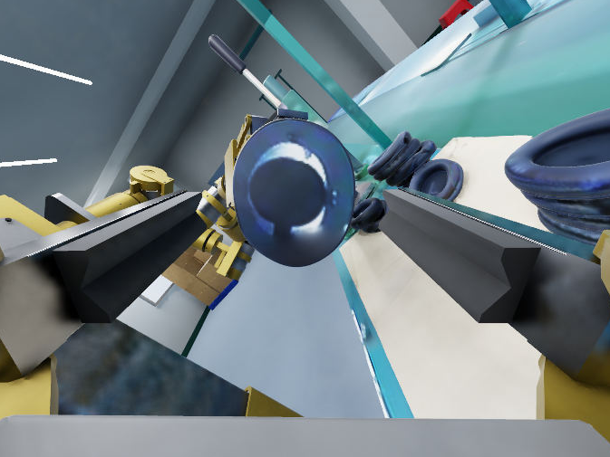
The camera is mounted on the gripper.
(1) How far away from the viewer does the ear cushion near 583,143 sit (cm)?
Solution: The ear cushion near 583,143 is at a depth of 20.7cm.
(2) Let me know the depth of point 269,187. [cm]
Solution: Seen from the camera, point 269,187 lies at a depth of 14.1cm.
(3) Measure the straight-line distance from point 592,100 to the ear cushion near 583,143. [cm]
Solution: The distance of point 592,100 from the ear cushion near 583,143 is about 19.8cm.
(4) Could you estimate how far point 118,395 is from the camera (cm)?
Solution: Measured from the camera, point 118,395 is 30.2cm away.
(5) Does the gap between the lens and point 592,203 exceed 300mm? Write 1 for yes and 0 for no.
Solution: 0
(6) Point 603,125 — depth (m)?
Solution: The camera is separated from point 603,125 by 0.191m.
